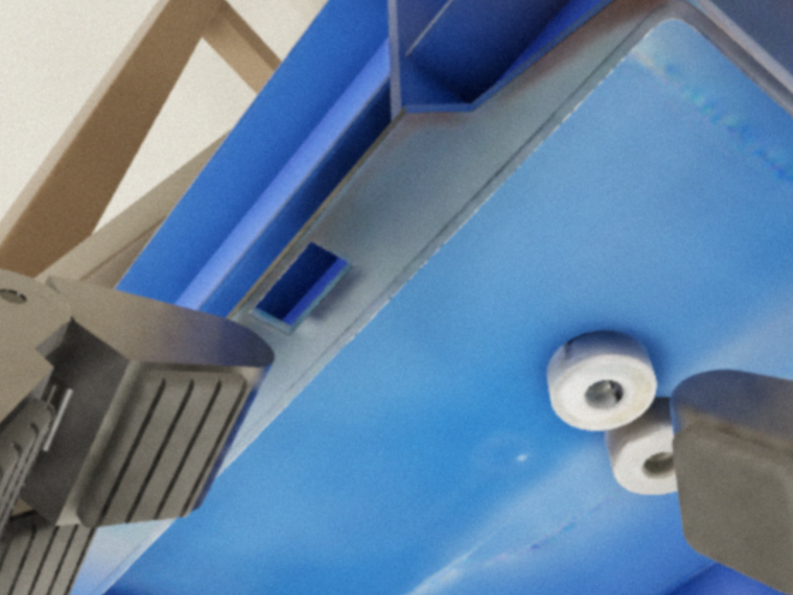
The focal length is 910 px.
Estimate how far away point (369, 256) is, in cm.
15.4
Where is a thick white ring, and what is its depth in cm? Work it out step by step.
Position in the image: (598, 402)
Edges: (548, 390), (652, 370)
Apparent size = sqrt((652 - 548)^2 + (390 - 370)^2) = 106 px
Actual size: about 3.7 cm
Depth = focal length * actual size / apparent size = 910 * 3.7 / 106 = 31.8 cm
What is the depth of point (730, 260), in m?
0.299
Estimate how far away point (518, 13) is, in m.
0.155
